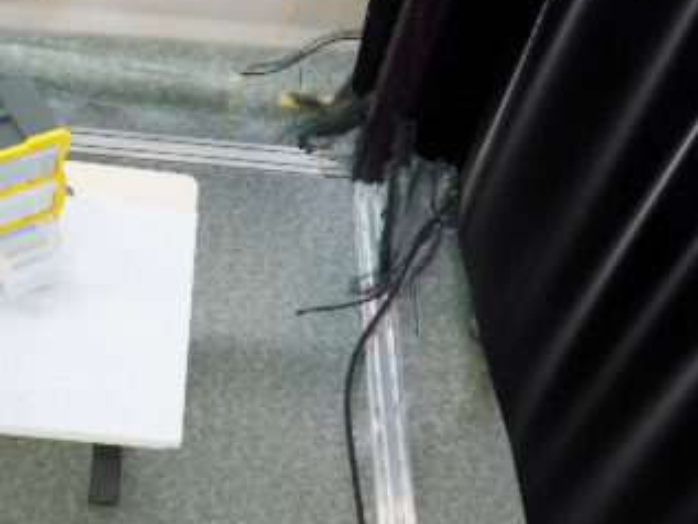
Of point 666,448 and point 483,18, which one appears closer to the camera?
point 666,448

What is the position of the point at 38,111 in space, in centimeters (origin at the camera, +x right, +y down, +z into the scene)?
(-50.5, -24.5, 237.1)

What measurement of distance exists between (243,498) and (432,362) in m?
0.58

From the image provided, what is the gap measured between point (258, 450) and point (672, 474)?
97.6 cm

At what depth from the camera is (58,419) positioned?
2394 millimetres

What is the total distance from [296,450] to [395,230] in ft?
2.02

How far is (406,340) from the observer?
3360 mm

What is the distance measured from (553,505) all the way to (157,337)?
95.4cm

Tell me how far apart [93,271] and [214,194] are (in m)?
0.94

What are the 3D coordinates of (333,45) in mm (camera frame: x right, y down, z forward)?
(-41, -574, 3883)

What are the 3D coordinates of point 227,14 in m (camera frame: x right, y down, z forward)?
(-0.320, -0.653, 3.868)

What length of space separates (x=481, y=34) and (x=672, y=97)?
0.87m

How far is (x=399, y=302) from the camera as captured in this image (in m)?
3.42

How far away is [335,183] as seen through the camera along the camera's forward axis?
3598 mm

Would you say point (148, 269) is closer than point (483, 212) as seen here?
Yes

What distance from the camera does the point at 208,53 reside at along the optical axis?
3.77 metres

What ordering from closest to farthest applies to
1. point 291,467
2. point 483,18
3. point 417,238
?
point 291,467 < point 483,18 < point 417,238

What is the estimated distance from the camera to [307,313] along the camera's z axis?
10.974 ft

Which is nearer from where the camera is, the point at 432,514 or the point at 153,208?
the point at 153,208

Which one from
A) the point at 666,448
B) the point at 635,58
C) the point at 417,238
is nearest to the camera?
the point at 666,448

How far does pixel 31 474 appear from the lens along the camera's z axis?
295.5 cm

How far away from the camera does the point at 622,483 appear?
2644 mm

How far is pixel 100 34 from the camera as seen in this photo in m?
3.73
